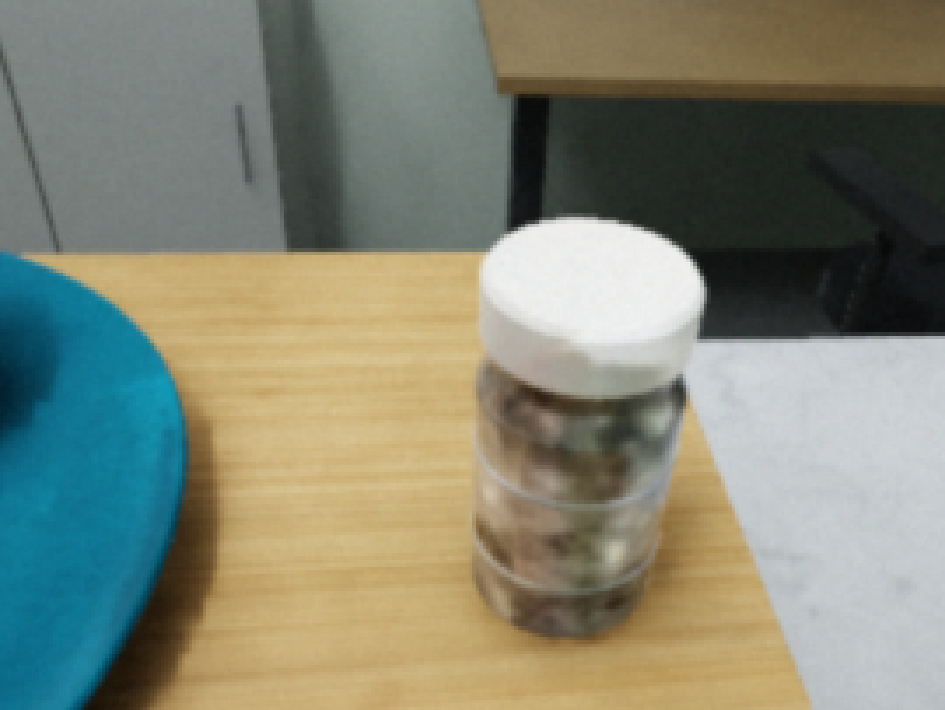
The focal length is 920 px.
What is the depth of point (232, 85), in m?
1.528
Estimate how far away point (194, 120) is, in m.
1.554
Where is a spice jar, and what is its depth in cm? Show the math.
Pixel: (554, 575)
Endpoints: (472, 491), (664, 512)
Apparent span = √((664 - 472)² + (512 - 491)²) = 193 px
Physical span ≈ 4.1 cm
Distance = focal length × physical span / apparent span = 920 × 4.1 / 193 = 19.5 cm
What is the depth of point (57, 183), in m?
1.586
